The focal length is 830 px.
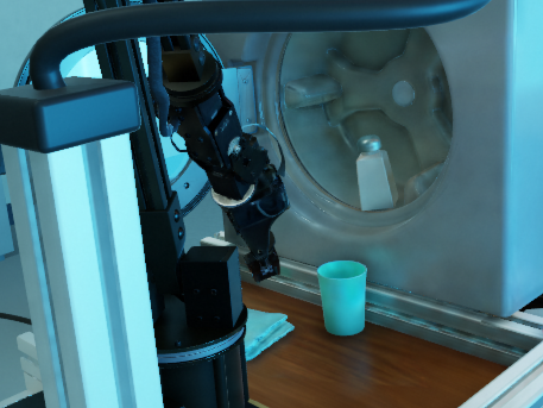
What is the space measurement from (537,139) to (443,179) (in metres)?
0.087

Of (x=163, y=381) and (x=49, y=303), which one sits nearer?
(x=49, y=303)

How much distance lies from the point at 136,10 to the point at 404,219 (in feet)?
1.912

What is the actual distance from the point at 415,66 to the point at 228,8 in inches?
24.66

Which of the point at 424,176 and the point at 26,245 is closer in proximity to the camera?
the point at 26,245

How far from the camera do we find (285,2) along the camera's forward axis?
29.1cm

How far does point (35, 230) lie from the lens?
327 millimetres

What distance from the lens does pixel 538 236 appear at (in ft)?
2.540

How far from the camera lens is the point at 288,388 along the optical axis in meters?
0.751

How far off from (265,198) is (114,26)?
0.432m

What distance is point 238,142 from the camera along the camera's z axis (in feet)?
2.171

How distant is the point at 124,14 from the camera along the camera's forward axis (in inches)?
11.70

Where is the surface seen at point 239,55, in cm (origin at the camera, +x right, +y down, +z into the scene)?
(-3.5, -16.3, 90.9)

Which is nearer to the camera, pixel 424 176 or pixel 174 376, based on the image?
pixel 174 376

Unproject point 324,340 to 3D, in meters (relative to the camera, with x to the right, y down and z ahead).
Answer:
(0.053, 0.137, 0.835)

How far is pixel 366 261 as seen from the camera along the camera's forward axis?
858 mm

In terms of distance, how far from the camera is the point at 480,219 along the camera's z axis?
2.453ft
